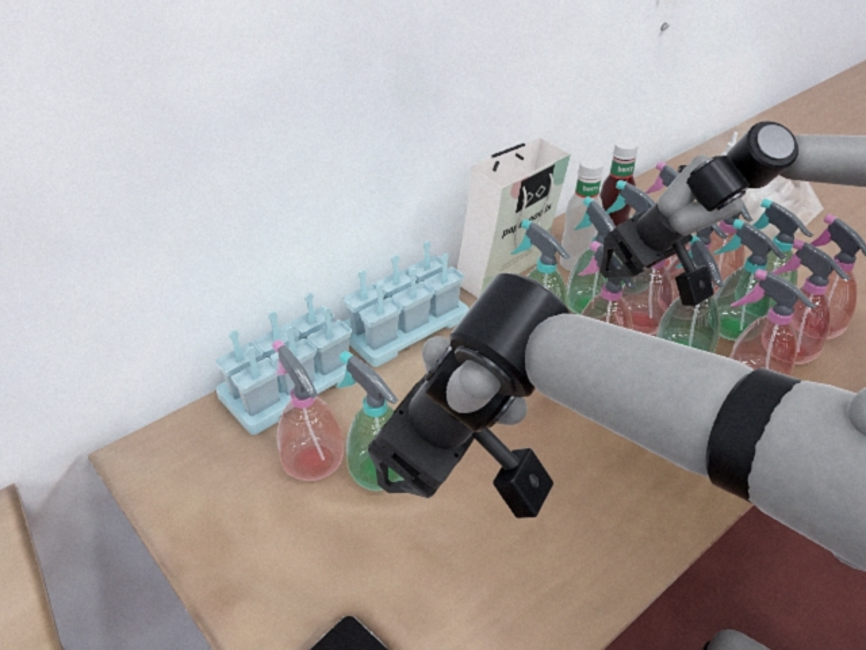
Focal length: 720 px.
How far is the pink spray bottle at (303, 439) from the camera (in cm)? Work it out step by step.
Physical size ≈ 8.6 cm
Opposite edges: (277, 444), (342, 434)
Size in the image = √((342 - 277)² + (444 - 434)²) = 66 px
Depth = focal length × physical size / size in the image = 720 × 8.6 / 66 = 93.8 cm
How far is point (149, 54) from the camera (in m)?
0.810
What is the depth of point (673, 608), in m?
1.612
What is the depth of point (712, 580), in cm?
166.2
